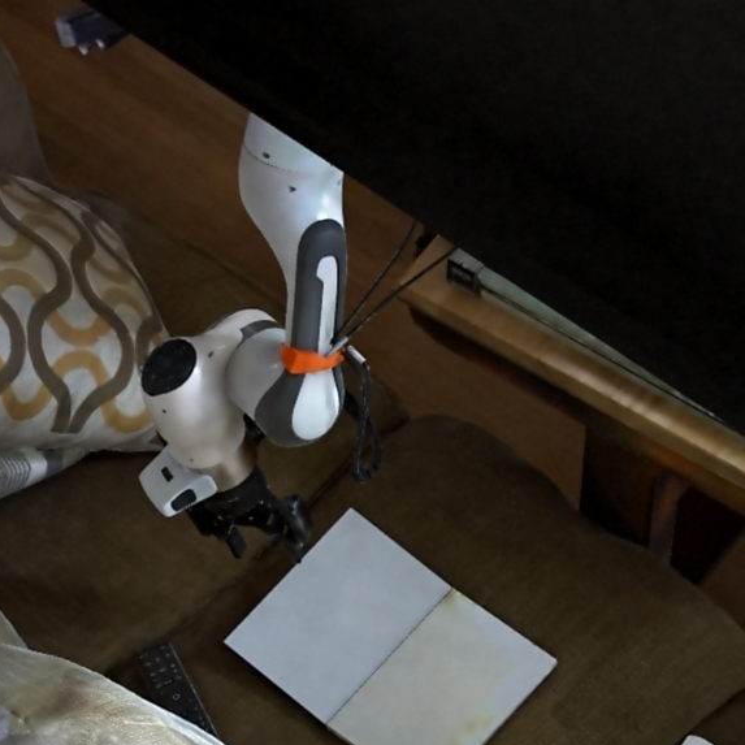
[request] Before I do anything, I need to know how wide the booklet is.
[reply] 0.31 metres
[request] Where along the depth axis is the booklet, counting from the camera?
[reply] 4.38 metres
